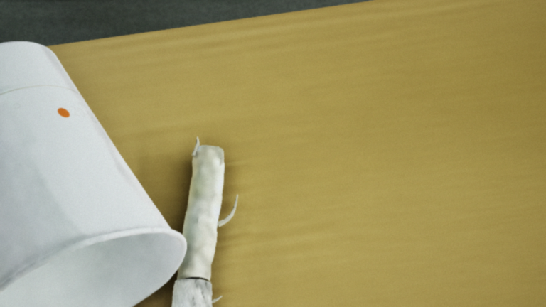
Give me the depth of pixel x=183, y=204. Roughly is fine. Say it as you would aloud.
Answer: fifty-four centimetres
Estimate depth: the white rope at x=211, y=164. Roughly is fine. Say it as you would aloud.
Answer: fifty-three centimetres
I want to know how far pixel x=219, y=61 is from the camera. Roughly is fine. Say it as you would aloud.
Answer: fifty-seven centimetres
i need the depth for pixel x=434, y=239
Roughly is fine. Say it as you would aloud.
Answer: fifty-four centimetres
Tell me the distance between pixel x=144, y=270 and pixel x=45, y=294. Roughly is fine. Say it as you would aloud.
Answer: four centimetres
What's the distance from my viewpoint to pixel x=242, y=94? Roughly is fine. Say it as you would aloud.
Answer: fifty-seven centimetres
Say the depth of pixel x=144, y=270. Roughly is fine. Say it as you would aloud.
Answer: fifty-two centimetres
